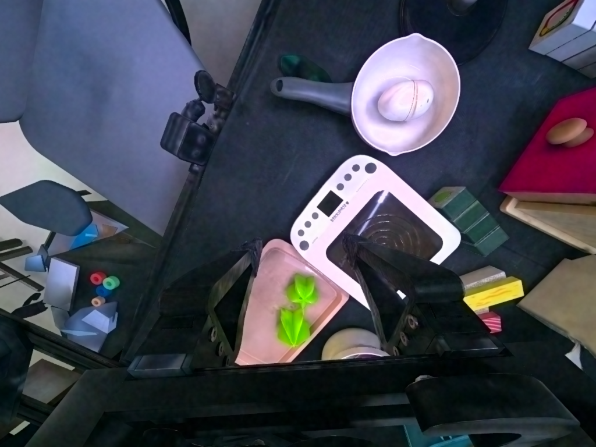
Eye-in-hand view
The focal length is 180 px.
Input: How far should you strafe to line up with the yellow block at (475, 295)?
Output: 236 mm to the right, approximately.
Input: How much reach is still needed along the approach axis to get level with the white rectangular block at (570, 48)?
Output: 145 mm along the approach axis.
Input: How far in front of the end effector tip, along its axis, is the yellow block at (475, 295)?
Output: Something like 27 mm.
Input: Moving forward 170 mm along where it's aimed, does the hand stay short of the toy egg at (404, 105)? Answer yes or no.
Output: No
Input: Would you say the surface at (357, 332) is less than 99 mm from the gripper's fingertips? Answer yes or no.
Output: No
Input: How far do I need to slide sideways to line up with the green vegetable at (302, 291)?
Output: Just about 5 mm to the right.
